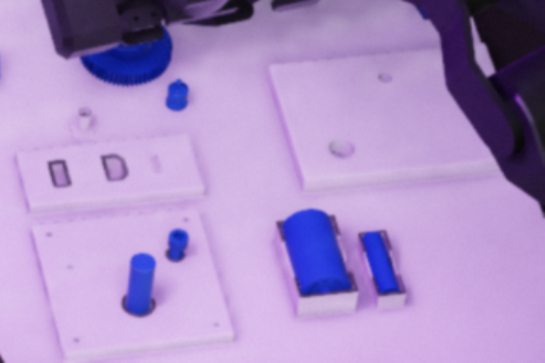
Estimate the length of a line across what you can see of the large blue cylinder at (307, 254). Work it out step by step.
Physical size ~ 3.3 cm
Opposite edges: (290, 260), (338, 245)
Apparent size = sqrt((338 - 290)**2 + (260 - 245)**2) = 50 px
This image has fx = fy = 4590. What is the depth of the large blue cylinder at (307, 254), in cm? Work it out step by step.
Depth = focal length * physical size / apparent size = 4590 * 3.3 / 50 = 302.9 cm
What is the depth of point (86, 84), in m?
3.056
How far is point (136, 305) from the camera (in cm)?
290.0
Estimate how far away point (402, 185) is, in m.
3.004
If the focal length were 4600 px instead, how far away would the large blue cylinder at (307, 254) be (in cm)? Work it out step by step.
Depth = focal length * physical size / apparent size = 4600 * 3.3 / 50 = 303.6 cm
